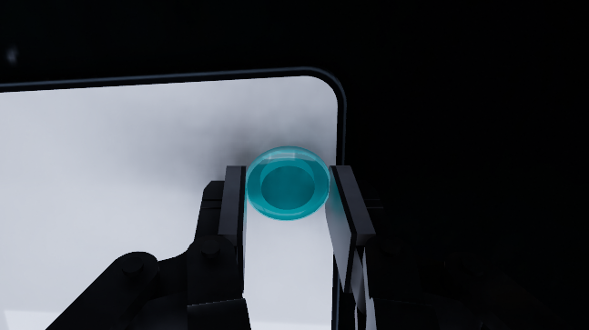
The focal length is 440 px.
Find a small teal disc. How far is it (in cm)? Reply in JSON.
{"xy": [288, 168], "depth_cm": 14.5}
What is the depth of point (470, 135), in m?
0.16
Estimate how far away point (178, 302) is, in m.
0.11
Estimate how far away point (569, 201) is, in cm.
17.3
